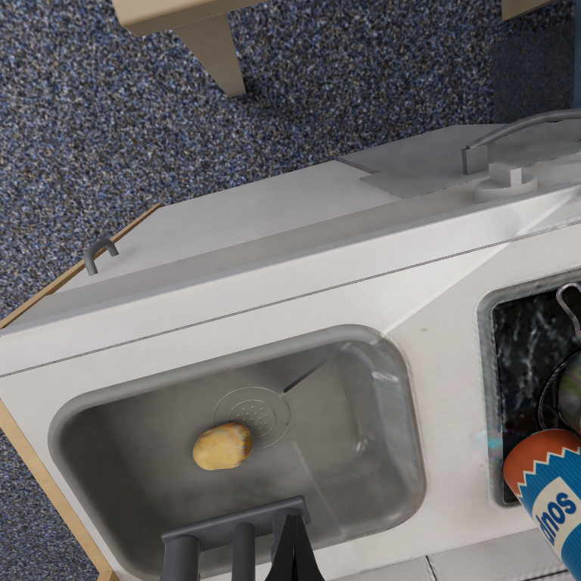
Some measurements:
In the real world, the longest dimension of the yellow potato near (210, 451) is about 2 in.
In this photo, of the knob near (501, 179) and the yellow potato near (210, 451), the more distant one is the yellow potato.
